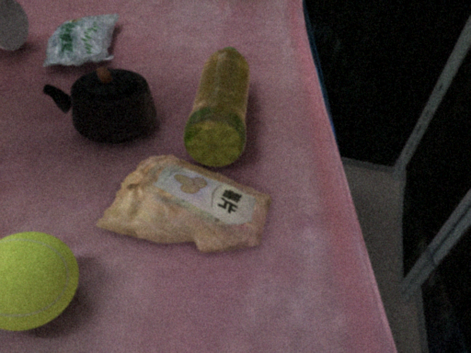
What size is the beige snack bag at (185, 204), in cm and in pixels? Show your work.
Real size ≈ 14.2 cm
Edge pixels: (121, 187), (264, 225)
Size in pixels = √((264 - 121)² + (225 - 187)²) = 148 px
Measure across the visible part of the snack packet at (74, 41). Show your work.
Real size ≈ 9.6 cm
Edge pixels: (47, 44), (111, 38)
Size in pixels = √((111 - 47)² + (44 - 38)²) = 64 px
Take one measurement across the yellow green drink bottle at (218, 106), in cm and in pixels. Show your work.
Real size ≈ 6.0 cm
Edge pixels: (193, 105), (246, 109)
Size in pixels = √((246 - 193)² + (109 - 105)²) = 53 px
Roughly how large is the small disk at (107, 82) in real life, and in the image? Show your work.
Real size ≈ 6.0 cm
Edge pixels: (80, 82), (135, 82)
Size in pixels = 135 - 80 = 55 px
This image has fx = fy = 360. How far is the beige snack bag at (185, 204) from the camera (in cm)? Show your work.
Distance from the camera = focal length × real size / size in pixels = 360 × 14.2 / 148 = 34.5 cm
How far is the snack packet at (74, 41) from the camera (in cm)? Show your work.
Distance from the camera = focal length × real size / size in pixels = 360 × 9.6 / 64 = 54.0 cm
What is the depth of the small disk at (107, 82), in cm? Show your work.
Distance from the camera = focal length × real size / size in pixels = 360 × 6.0 / 55 = 39.3 cm
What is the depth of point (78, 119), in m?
0.40
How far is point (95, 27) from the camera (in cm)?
59.4
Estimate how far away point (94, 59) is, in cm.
52.6
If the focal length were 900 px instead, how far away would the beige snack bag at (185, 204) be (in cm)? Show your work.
Distance from the camera = focal length × real size / size in pixels = 900 × 14.2 / 148 = 86.4 cm
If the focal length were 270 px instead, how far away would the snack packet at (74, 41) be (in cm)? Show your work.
Distance from the camera = focal length × real size / size in pixels = 270 × 9.6 / 64 = 40.5 cm
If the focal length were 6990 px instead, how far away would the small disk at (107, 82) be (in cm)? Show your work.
Distance from the camera = focal length × real size / size in pixels = 6990 × 6.0 / 55 = 762.5 cm
